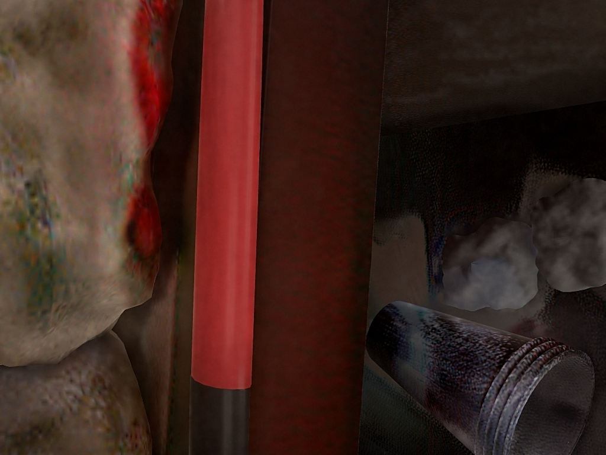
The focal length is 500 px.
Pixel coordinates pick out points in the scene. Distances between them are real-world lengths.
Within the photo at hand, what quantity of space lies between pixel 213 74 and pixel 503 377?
0.263 metres

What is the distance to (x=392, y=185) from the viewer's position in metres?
0.471

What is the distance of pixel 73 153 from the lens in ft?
0.274

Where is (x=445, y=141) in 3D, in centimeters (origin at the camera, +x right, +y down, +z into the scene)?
(12.2, -7.3, 42.4)

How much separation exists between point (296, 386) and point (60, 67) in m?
0.066

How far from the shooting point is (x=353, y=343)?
9.4 centimetres

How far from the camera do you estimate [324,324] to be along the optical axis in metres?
0.089

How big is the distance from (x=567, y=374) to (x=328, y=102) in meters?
0.309

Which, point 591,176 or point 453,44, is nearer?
point 453,44

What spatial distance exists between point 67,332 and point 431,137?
390mm

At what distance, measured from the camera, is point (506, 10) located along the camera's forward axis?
20.7 centimetres

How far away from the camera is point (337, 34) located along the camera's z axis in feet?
0.291

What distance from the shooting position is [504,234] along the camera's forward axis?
1.115 ft

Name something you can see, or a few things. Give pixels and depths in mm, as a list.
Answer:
- crumpled tissue (471, 268): 356 mm
- red rod (241, 131): 73 mm

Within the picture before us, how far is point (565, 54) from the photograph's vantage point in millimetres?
250

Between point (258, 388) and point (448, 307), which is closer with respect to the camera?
point (258, 388)

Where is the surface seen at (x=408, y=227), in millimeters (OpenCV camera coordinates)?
(96, 0, 452)

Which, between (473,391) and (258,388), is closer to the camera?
(258,388)
